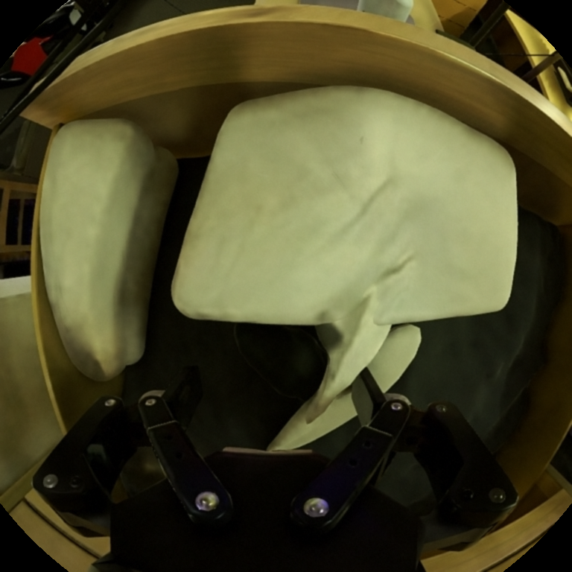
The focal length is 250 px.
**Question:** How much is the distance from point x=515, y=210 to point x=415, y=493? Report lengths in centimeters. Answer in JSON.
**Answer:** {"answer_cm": 31.9}

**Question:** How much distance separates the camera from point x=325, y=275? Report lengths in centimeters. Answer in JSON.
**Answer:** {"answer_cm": 10.3}

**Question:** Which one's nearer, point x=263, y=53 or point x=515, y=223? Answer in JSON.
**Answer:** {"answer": "point x=263, y=53"}

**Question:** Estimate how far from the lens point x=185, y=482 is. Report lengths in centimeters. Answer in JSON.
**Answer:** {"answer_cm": 4.5}

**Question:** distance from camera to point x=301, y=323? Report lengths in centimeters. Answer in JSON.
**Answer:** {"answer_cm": 10.5}

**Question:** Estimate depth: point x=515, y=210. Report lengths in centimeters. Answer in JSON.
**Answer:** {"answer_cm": 10.2}

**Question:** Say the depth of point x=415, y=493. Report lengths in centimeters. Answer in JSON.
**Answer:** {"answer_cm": 19.9}

